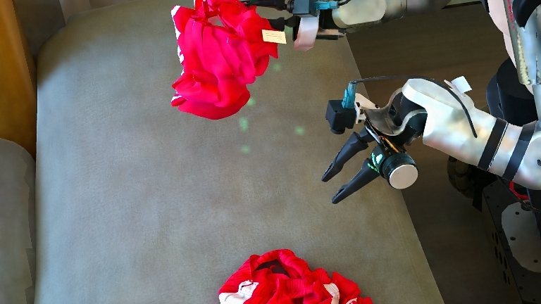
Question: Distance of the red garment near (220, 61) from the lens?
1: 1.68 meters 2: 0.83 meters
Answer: 1: 1.68 meters

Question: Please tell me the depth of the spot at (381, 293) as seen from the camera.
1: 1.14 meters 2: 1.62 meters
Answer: 2: 1.62 meters

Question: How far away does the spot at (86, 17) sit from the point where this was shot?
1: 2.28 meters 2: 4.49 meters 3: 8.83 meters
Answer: 1: 2.28 meters

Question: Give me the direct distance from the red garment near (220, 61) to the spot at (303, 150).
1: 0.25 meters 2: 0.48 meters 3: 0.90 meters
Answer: 1: 0.25 meters

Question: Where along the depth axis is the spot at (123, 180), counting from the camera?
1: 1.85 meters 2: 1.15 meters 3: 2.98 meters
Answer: 1: 1.85 meters

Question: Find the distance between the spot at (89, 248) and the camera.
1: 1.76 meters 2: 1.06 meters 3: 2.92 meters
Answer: 1: 1.76 meters

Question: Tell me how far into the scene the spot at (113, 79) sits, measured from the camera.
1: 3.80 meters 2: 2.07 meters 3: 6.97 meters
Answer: 2: 2.07 meters

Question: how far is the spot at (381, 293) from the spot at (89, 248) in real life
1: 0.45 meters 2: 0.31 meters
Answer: 1: 0.45 meters

